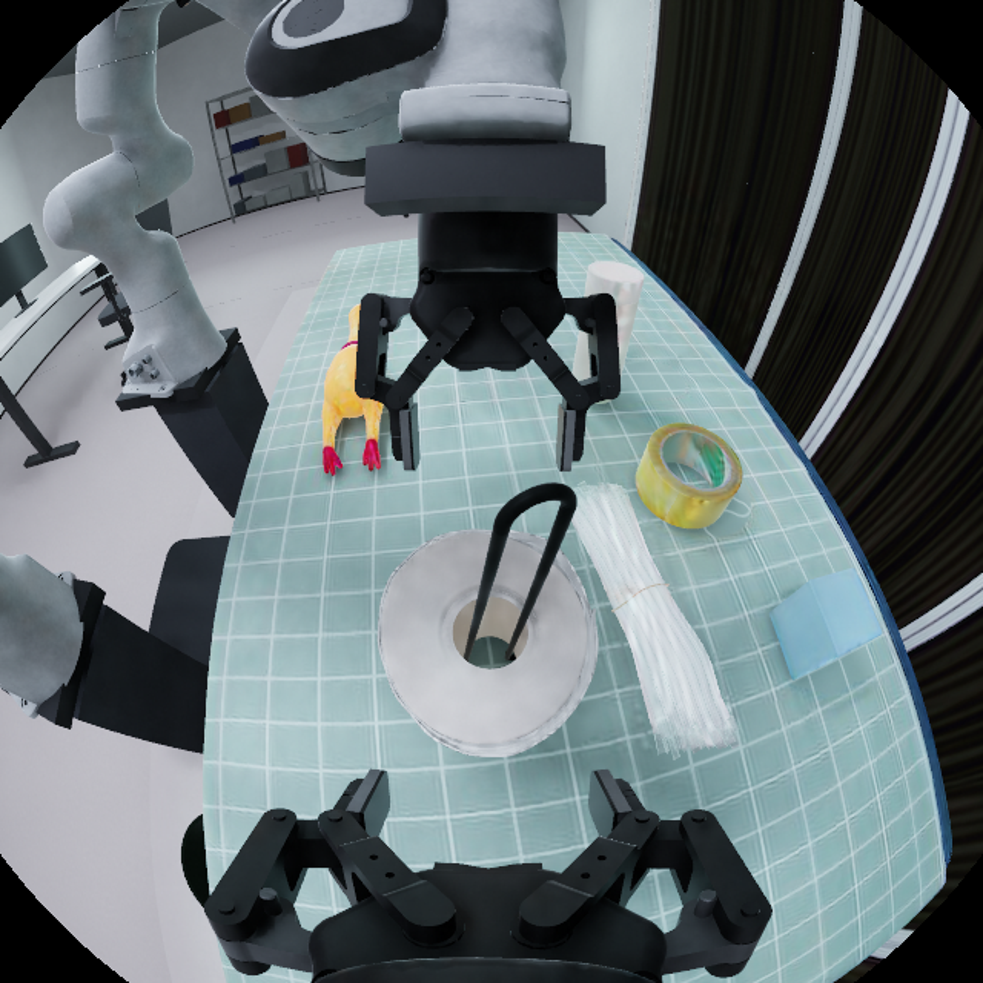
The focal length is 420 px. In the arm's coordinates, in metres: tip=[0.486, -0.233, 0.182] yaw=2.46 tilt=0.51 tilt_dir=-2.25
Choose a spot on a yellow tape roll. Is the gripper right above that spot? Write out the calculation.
Yellow tape roll: pixel (665, 444)
Where the gripper would land: (490, 778)
Offset right in the image ≈ 0.183 m
Offset up in the image ≈ 0.295 m
Image right, in the arm's axes = (cos(yaw), sin(yaw)) = (cos(2.46), sin(2.46)) = (-0.777, 0.630)
Image up, in the arm's axes = (-sin(yaw), cos(yaw)) = (-0.630, -0.777)
Move = offset right × image right + offset up × image up = 0.183 × (-0.777, 0.630) + 0.295 × (-0.630, -0.777) = (-0.328, -0.114) m
New position = tip + move = (0.486, -0.233) + (-0.328, -0.114) = (0.158, -0.347) m
Distance to move = √((-0.328)² + (-0.114)²) = 0.347 m
Lined up (within 0.02 m)? 0.347 ≥ 0.02, so no
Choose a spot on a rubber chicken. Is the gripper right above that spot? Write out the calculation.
Rubber chicken: pixel (334, 398)
Where the gripper would land: (490, 778)
Offset right in the image ≈ -0.176 m
Offset up in the image ≈ 0.365 m
Image right, in the arm's axes = (cos(yaw), sin(yaw)) = (cos(2.46), sin(2.46)) = (-0.777, 0.630)
Image up, in the arm's axes = (-sin(yaw), cos(yaw)) = (-0.630, -0.777)
Move = offset right × image right + offset up × image up = -0.176 × (-0.777, 0.630) + 0.365 × (-0.630, -0.777) = (-0.093, -0.394) m
New position = tip + move = (0.486, -0.233) + (-0.093, -0.394) = (0.393, -0.627) m
Distance to move = √((-0.093)² + (-0.394)²) = 0.405 m
Lined up (within 0.02 m)? 0.405 ≥ 0.02, so no
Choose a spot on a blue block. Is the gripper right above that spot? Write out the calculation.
Blue block: pixel (850, 622)
Where the gripper would land: (490, 778)
Offset right in the image ≈ 0.297 m
Offset up in the image ≈ 0.071 m
Image right, in the arm's axes = (cos(yaw), sin(yaw)) = (cos(2.46), sin(2.46)) = (-0.777, 0.630)
Image up, in the arm's axes = (-sin(yaw), cos(yaw)) = (-0.630, -0.777)
Move = offset right × image right + offset up × image up = 0.297 × (-0.777, 0.630) + 0.071 × (-0.630, -0.777) = (-0.275, 0.132) m
New position = tip + move = (0.486, -0.233) + (-0.275, 0.132) = (0.211, -0.101) m
Distance to move = √((-0.275)² + 0.132²) = 0.305 m
Lined up (within 0.02 m)? 0.305 ≥ 0.02, so no
